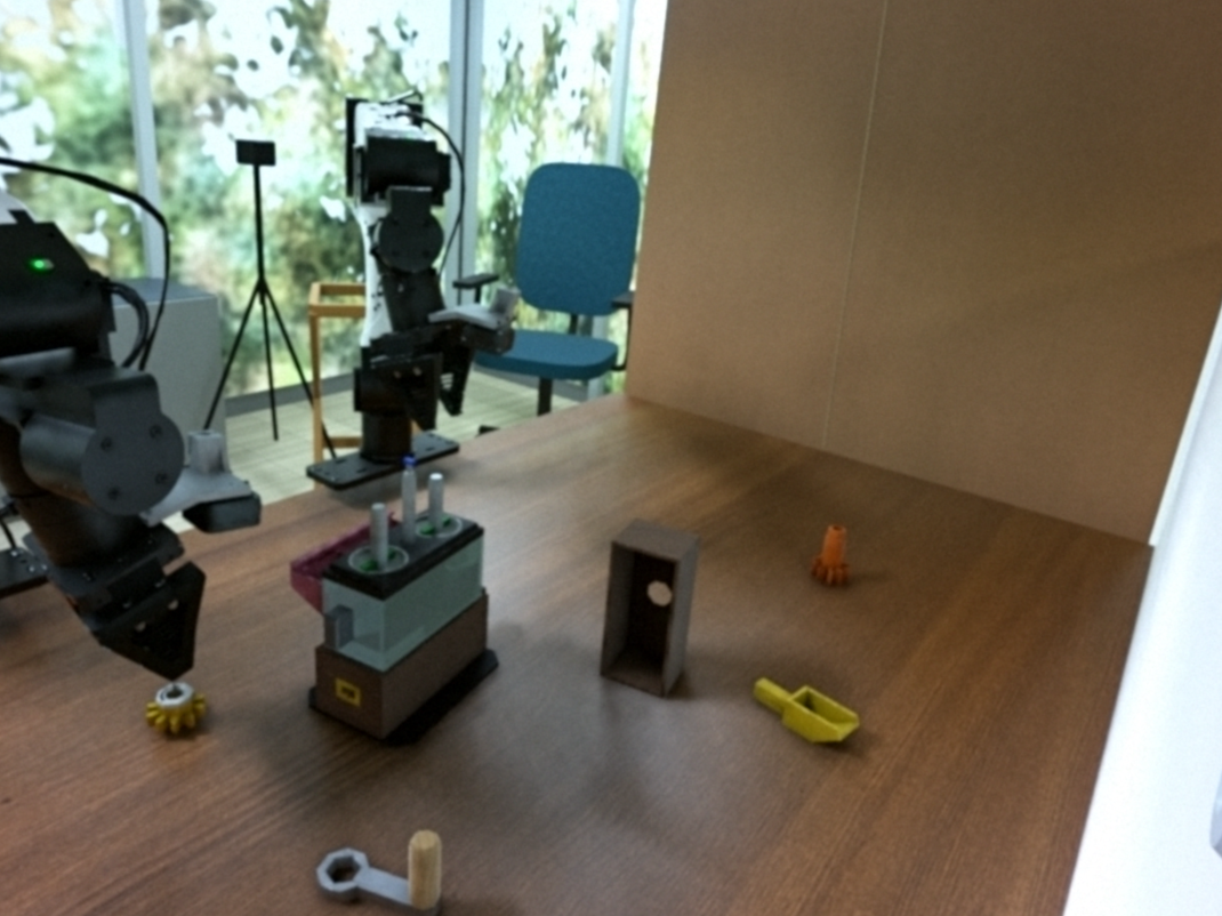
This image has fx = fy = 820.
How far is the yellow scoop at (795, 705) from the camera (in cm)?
61.7
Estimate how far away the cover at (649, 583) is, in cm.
67.2
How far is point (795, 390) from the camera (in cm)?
126.2
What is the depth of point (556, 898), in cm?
47.7
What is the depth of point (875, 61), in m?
1.11
